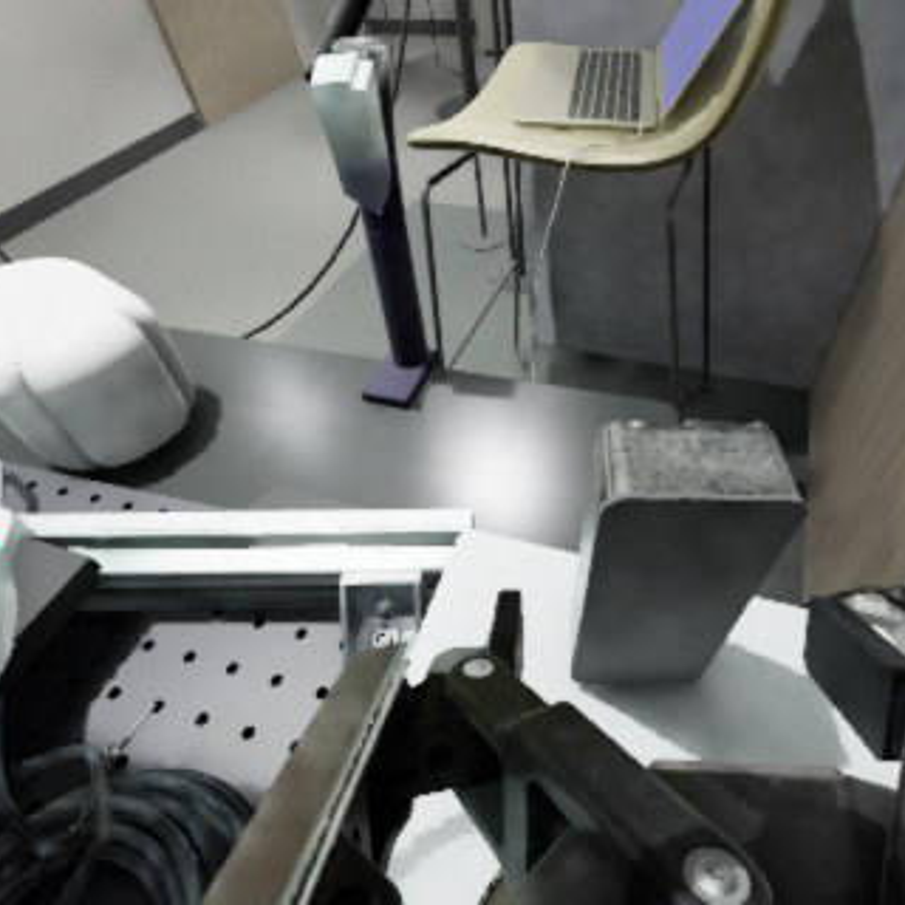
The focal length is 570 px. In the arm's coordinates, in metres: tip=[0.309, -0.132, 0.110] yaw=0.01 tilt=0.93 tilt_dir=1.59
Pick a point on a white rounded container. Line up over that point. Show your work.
White rounded container: at (9, 349)
Going straight down, the gripper lands at: (625, 708)
Offset right in the image ≈ -0.344 m
Offset up in the image ≈ 0.174 m
Image right, in the arm's axes = (cos(yaw), sin(yaw)) = (cos(0.01), sin(0.01)) = (1.000, 0.010)
Image up, in the arm's axes = (-sin(yaw), cos(yaw)) = (-0.010, 1.000)
Move = offset right × image right + offset up × image up = -0.344 × (1.000, 0.010) + 0.174 × (-0.010, 1.000) = (-0.346, 0.171) m
Target = tip + move = (0.309, -0.132) + (-0.346, 0.171) = (-0.037, 0.039) m
Distance to move = √((-0.346)² + 0.171²) = 0.386 m
Lined up to begin with (within 0.02 m)? 0.386 ≥ 0.02, so no
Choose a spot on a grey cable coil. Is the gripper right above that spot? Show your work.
Grey cable coil: at (69, 821)
Going straight down, the gripper lands at: (625, 708)
Offset right in the image ≈ -0.231 m
Offset up in the image ≈ -0.042 m
Image right, in the arm's axes = (cos(yaw), sin(yaw)) = (cos(0.01), sin(0.01)) = (1.000, 0.010)
Image up, in the arm's axes = (-sin(yaw), cos(yaw)) = (-0.010, 1.000)
Move = offset right × image right + offset up × image up = -0.231 × (1.000, 0.010) + (-0.042) × (-0.010, 1.000) = (-0.231, -0.044) m
Target = tip + move = (0.309, -0.132) + (-0.231, -0.044) = (0.078, -0.176) m
Distance to move = √((-0.231)² + (-0.044)²) = 0.235 m
Lined up (within 0.02 m)? 0.235 ≥ 0.02, so no
